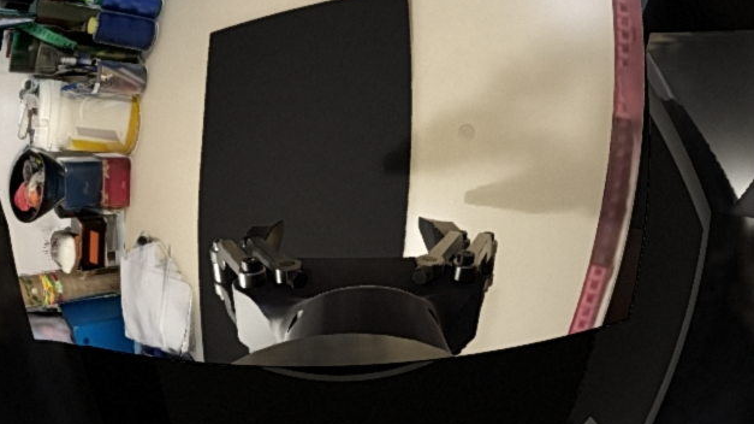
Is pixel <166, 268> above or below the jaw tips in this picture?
Pixel <166, 268> appears below the jaw tips in the picture.

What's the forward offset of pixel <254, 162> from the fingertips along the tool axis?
0.142 metres forward.

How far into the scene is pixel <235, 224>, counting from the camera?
About 0.406 metres from the camera.

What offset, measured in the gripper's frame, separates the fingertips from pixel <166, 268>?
Estimate: 0.261 metres to the left, 0.149 metres down and 0.225 metres forward.

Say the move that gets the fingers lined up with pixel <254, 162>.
Approximately 0.097 metres to the left and 0.019 metres up.

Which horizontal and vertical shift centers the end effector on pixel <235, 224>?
Shift it 0.125 metres to the left and 0.053 metres down.

